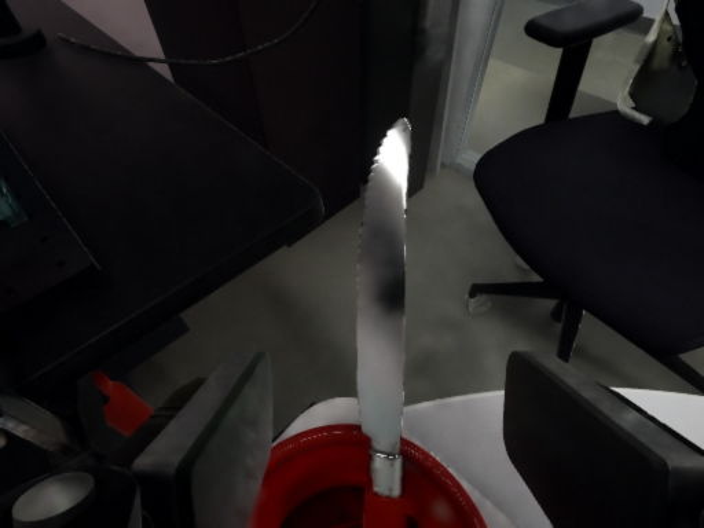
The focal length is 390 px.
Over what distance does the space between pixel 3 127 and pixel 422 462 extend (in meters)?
0.396

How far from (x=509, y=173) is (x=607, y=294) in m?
0.288

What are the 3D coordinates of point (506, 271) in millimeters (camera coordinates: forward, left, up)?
(1200, -473, -23)

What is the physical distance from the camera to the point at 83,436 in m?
0.207

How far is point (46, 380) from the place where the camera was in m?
0.189

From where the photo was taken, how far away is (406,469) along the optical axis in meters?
0.140

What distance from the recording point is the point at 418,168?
132.0 cm

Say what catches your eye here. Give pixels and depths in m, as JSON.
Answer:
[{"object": "office chair", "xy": [578, 204], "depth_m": 0.723}, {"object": "knife", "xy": [382, 205], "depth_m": 0.127}]

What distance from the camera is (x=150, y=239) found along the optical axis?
0.237m

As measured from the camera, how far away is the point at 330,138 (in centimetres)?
111.5

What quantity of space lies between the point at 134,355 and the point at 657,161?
1.162 metres

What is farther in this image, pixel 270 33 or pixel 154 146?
pixel 270 33

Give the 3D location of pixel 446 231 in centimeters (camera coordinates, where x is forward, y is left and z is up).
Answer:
(130.5, -31.3, 10.7)

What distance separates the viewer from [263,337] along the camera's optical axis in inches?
41.98

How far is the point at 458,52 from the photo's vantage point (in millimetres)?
1231

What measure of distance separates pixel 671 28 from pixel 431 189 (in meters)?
0.799

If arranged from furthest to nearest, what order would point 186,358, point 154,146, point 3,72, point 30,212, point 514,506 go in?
point 186,358 > point 3,72 > point 154,146 > point 30,212 > point 514,506

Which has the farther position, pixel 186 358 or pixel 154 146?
pixel 186 358
